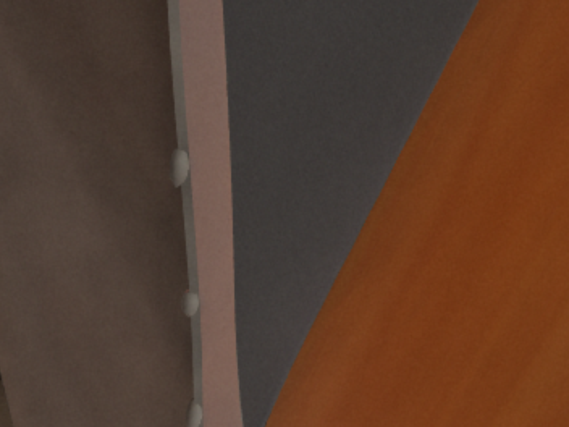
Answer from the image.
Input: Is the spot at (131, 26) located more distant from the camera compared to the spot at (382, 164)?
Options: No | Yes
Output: No
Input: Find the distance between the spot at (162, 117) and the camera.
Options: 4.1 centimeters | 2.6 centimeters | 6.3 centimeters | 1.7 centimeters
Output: 6.3 centimeters
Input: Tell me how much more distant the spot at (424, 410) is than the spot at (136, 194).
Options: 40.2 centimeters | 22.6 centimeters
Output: 22.6 centimeters
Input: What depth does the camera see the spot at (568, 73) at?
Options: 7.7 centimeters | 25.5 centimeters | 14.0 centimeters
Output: 25.5 centimeters
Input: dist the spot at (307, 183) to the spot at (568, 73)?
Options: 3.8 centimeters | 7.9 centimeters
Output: 7.9 centimeters
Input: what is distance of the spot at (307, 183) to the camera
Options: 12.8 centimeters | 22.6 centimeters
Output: 22.6 centimeters
